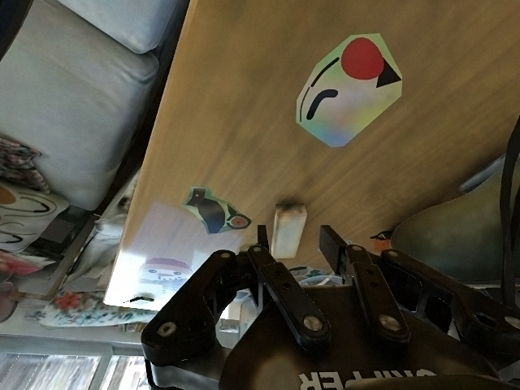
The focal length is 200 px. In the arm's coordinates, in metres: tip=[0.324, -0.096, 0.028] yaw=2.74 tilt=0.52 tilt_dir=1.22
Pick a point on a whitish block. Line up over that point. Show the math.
Whitish block: pixel (284, 236)
Going straight down, the gripper lands at: (289, 222)
Gap right in the image ≈ -0.002 m
Gap up in the image ≈ -0.023 m
Image right, in the arm's axes = (cos(yaw), sin(yaw)) = (cos(2.74), sin(2.74)) = (-0.920, 0.391)
Image up, in the arm's axes = (-sin(yaw), cos(yaw)) = (-0.391, -0.920)
Move = gap right × image right + gap up × image up = -0.002 × (-0.920, 0.391) + (-0.023) × (-0.391, -0.920) = (0.011, 0.020) m
New position = tip + move = (0.324, -0.096) + (0.011, 0.020) = (0.335, -0.076) m
Length of the move = √(0.011² + 0.020²) = 0.023 m
Lined up already (within 0.02 m)? 0.023 ≥ 0.02, so no
